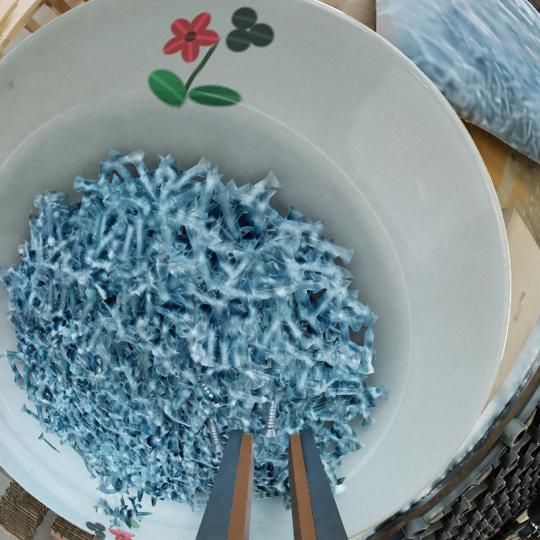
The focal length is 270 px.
[INFO] depth at the spot at 178,284: 2.7 in
[INFO] the spot at 229,176 depth: 2.7 in
[INFO] the spot at 339,429 to the spot at 178,284 dist: 2.7 in
